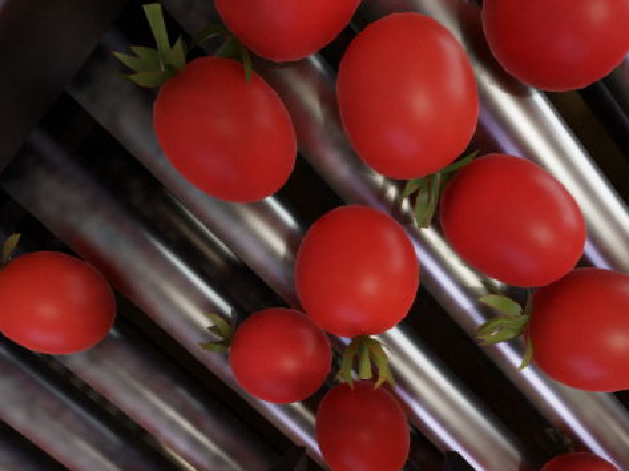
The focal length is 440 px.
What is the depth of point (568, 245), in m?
0.09
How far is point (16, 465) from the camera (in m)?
0.15
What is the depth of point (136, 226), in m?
0.12
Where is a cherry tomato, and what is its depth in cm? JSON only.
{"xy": [371, 430], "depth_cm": 10.5}
